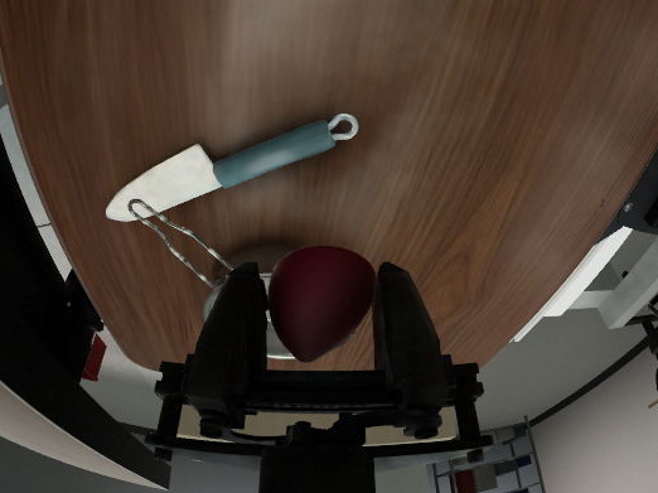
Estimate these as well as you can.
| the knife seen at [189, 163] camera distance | 153 millimetres |
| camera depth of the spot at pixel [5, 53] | 101 millimetres |
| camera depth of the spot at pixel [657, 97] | 129 millimetres |
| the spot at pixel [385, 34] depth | 120 millimetres |
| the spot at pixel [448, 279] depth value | 233 millimetres |
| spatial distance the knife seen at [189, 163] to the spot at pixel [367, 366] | 255 millimetres |
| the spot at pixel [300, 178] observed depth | 170 millimetres |
